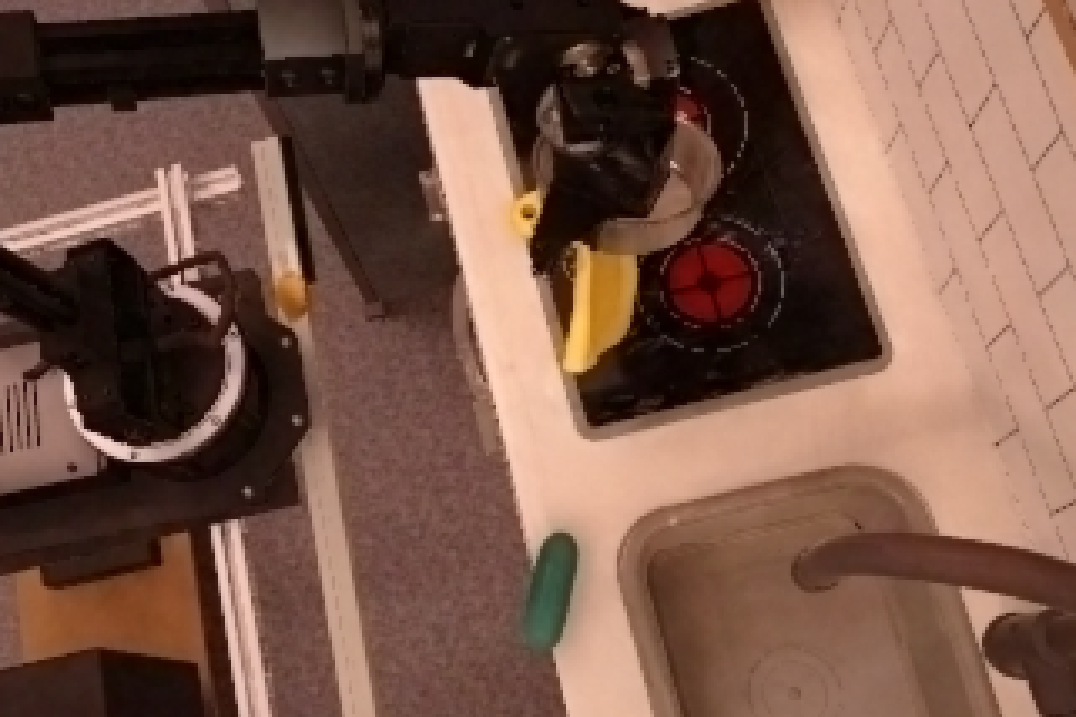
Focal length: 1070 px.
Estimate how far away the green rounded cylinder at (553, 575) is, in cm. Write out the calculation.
True size ≈ 7.1 cm
Endpoints: (539, 649), (562, 530)
Size in the image = √((562 − 539)² + (649 − 530)²) = 121 px
Depth = focal length × true size / size in the image = 1070 × 7.1 / 121 = 62.8 cm
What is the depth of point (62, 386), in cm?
67.0
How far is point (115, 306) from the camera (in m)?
0.59
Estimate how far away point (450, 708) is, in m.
1.27
